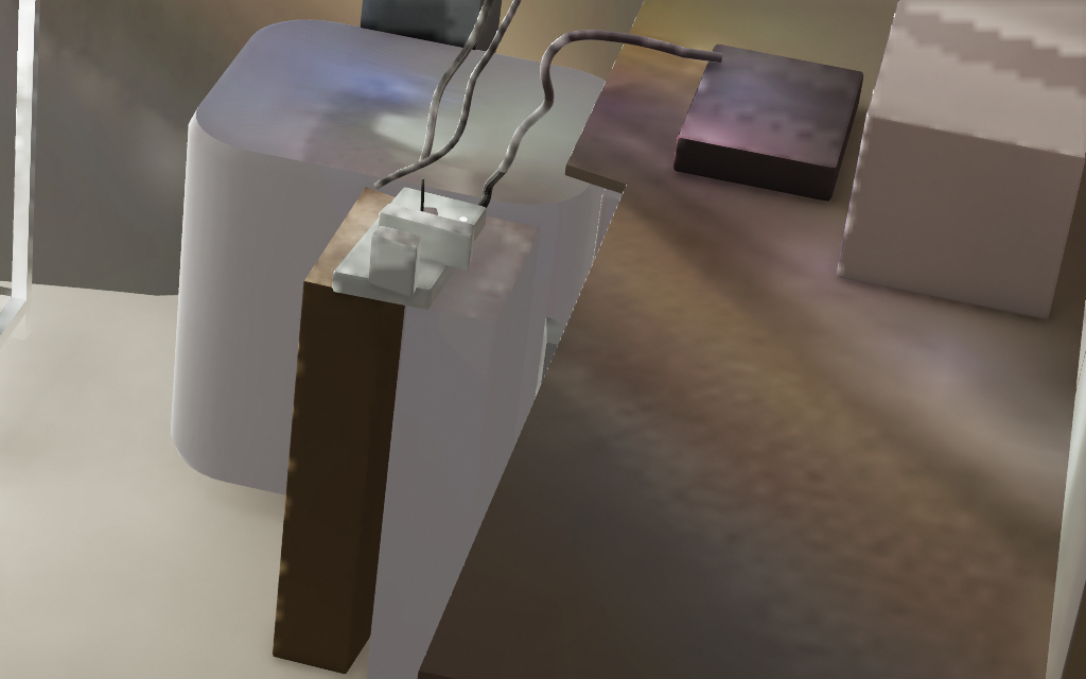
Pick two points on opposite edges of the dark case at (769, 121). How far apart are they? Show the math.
Real span ≈ 15.2 cm
Edges: (690, 106), (849, 137)
Span in the image = √((849 − 690)² + (137 − 106)²) = 162 px
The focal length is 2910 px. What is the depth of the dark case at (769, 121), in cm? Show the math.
Depth = focal length × real span / span in the image = 2910 × 15.2 / 162 = 273.0 cm
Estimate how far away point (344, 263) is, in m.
2.901
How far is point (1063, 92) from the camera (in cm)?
256.4
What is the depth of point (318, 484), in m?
3.025
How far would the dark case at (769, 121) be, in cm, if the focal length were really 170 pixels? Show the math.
Depth = focal length × real span / span in the image = 170 × 15.2 / 162 = 16.0 cm
